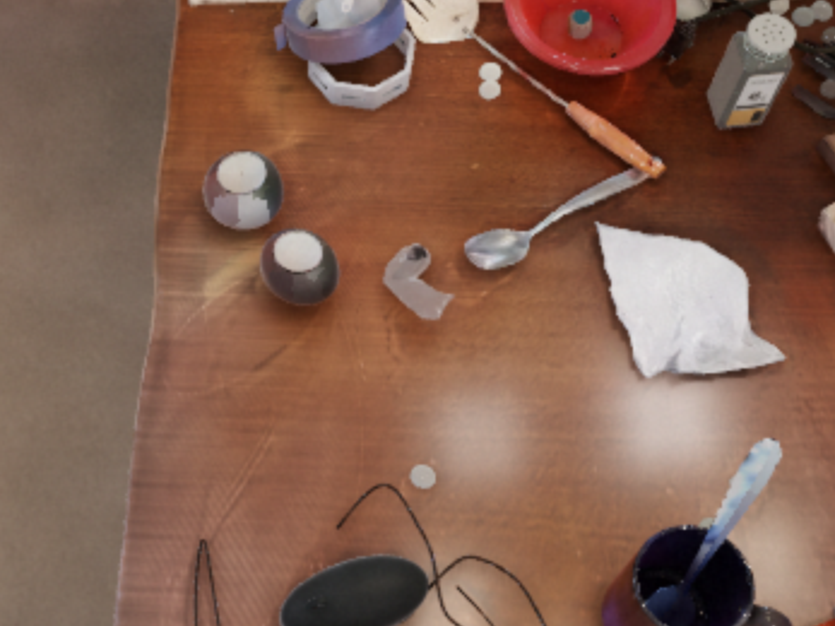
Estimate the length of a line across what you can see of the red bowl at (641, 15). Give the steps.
Actual span ≈ 15.1 cm
Edge pixels: (502, 4), (675, 4)
Span in pixels = 675 - 502 = 173 px
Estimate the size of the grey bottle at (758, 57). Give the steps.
Actual span ≈ 10.8 cm
Edge pixels: (724, 127), (779, 16)
Span in pixels = sqrt((779 - 724)^2 + (127 - 16)^2) = 124 px
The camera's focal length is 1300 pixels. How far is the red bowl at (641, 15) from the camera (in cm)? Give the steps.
Depth = focal length * actual span / span in pixels = 1300 * 15.1 / 173 = 113.5 cm
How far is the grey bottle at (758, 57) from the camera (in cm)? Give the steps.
Depth = focal length * actual span / span in pixels = 1300 * 10.8 / 124 = 113.2 cm
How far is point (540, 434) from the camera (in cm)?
102.7
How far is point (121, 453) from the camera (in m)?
1.858
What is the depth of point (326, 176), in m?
1.134
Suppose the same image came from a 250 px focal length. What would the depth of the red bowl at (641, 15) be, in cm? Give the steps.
Depth = focal length * actual span / span in pixels = 250 * 15.1 / 173 = 21.8 cm
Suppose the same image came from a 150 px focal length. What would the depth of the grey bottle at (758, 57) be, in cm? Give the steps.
Depth = focal length * actual span / span in pixels = 150 * 10.8 / 124 = 13.1 cm
